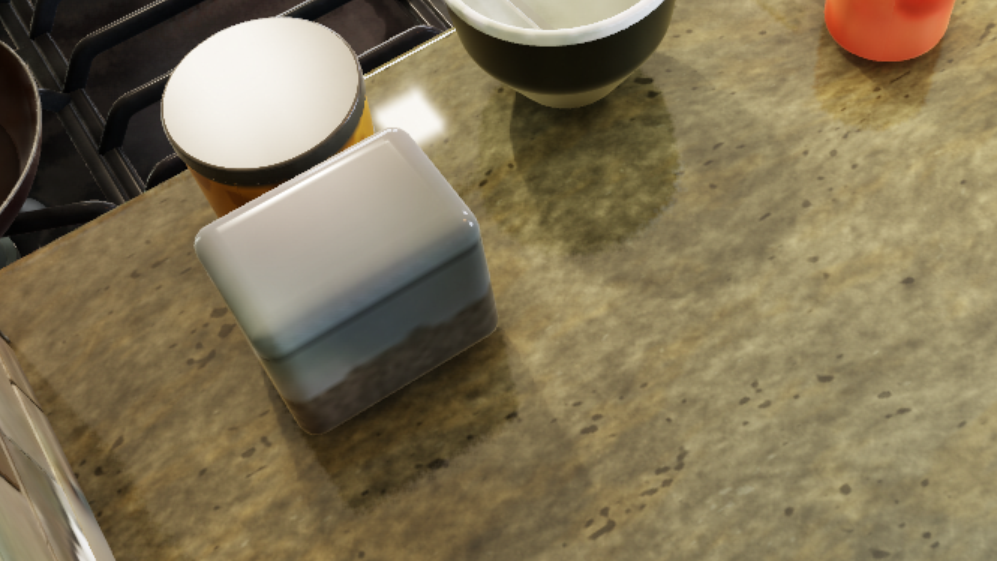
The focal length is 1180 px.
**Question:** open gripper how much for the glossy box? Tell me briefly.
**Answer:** 0.089 metres wide.

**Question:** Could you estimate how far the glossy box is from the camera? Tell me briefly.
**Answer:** 0.408 metres, roughly.

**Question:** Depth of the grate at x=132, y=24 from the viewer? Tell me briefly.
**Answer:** 0.731 metres from the camera.

